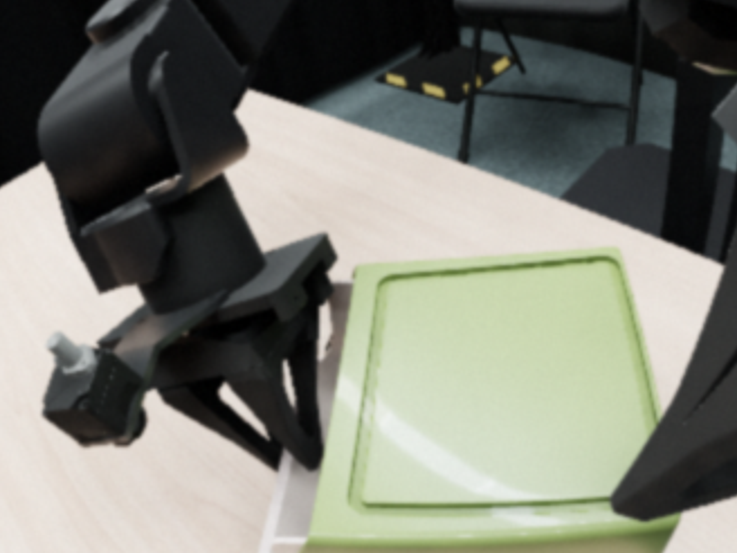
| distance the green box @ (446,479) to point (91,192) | 181mm |
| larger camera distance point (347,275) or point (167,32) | point (347,275) |
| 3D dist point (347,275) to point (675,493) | 376mm |
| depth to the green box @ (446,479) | 219mm |
